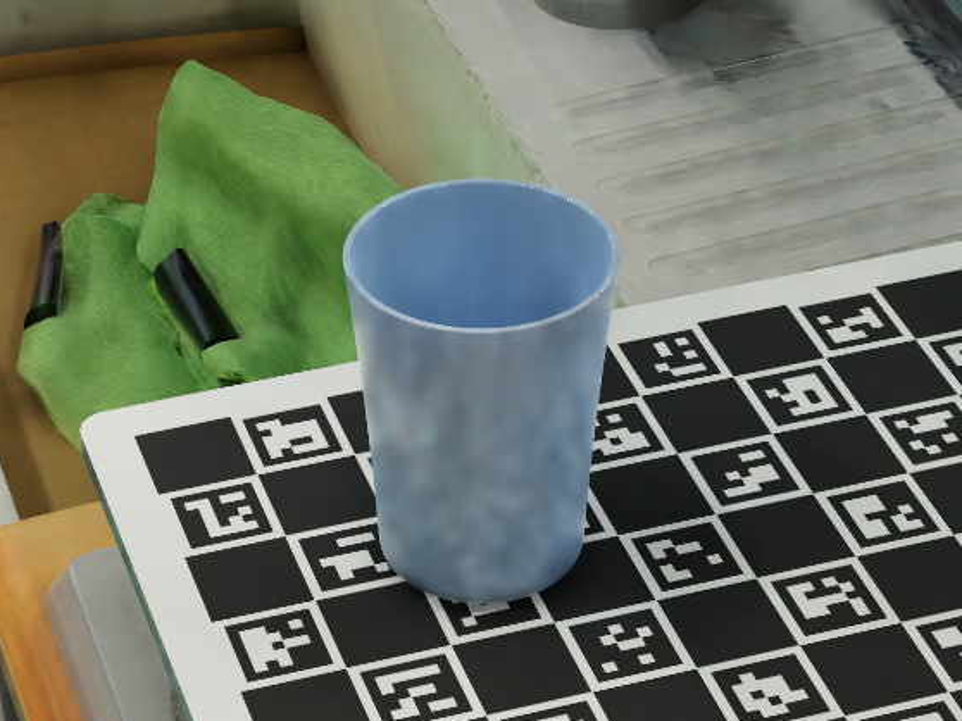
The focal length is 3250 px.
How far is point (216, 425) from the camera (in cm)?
65.0
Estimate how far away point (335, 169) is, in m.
0.871
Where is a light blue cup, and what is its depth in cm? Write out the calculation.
Location: (469, 514)
Opposite edges: (437, 596), (491, 179)
Size in pixels = √((491 − 437)² + (596 − 179)²) = 420 px
Actual size ≈ 7.7 cm
Distance = focal length × actual size ÷ size in pixels = 3250 × 7.7 ÷ 420 = 59.6 cm
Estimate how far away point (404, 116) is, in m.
0.934
